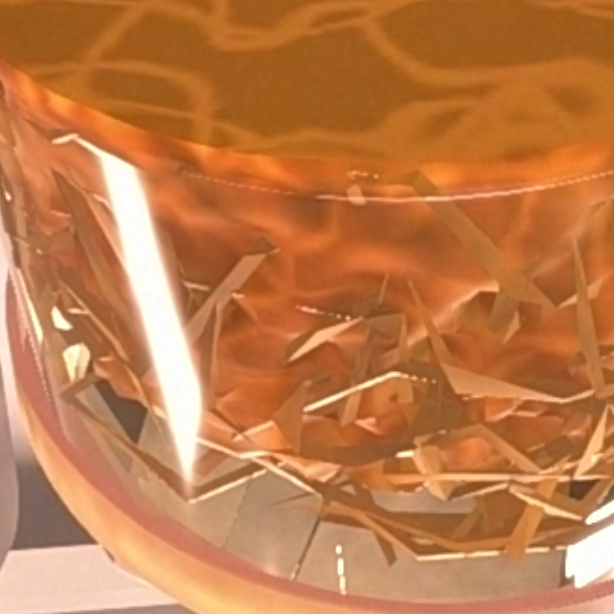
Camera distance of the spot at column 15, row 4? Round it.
11 centimetres
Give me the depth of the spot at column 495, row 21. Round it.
10 centimetres
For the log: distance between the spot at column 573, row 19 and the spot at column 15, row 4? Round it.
4 centimetres
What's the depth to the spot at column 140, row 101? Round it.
10 centimetres
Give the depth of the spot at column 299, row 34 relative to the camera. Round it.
11 centimetres
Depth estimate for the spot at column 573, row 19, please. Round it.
10 centimetres
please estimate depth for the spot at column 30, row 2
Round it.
11 centimetres
